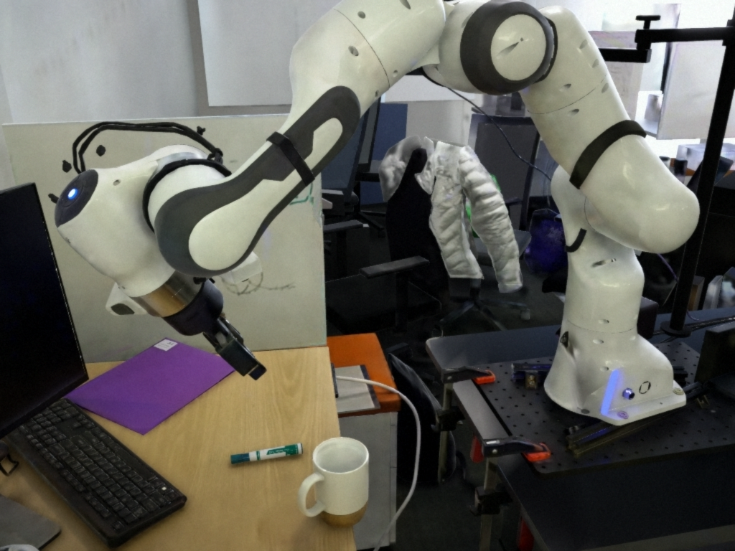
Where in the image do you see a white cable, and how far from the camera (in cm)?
(418,445), 174.4 cm

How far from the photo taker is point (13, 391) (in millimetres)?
960

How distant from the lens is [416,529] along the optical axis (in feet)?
6.617

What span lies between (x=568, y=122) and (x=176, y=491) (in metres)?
0.841

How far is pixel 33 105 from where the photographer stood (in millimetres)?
1816

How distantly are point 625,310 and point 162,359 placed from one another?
101.7cm

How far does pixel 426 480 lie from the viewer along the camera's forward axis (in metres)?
2.188

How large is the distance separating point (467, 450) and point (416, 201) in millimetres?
984

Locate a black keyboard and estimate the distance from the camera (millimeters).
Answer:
[103,483], 1064 millimeters

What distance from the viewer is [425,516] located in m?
2.065

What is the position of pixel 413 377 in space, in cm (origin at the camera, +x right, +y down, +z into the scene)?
(15.8, 34.6, 215.2)

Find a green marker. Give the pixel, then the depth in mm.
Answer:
(273, 451), 1150 mm

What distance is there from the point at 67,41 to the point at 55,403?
141.5 centimetres

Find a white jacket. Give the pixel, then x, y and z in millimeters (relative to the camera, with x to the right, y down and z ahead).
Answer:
(496, 231), at (451, -154, 2210)

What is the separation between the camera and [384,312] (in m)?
2.439

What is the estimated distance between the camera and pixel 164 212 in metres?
0.626

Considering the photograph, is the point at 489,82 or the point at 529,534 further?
the point at 529,534

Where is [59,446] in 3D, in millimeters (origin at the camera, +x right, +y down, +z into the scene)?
(-562, 312, 1151)

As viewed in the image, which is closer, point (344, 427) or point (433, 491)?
point (344, 427)

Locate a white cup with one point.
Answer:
(337, 488)

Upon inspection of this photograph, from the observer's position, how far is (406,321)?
2.407 m

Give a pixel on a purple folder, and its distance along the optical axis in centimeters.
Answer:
(115,397), 133.0 centimeters

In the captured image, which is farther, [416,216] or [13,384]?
[416,216]
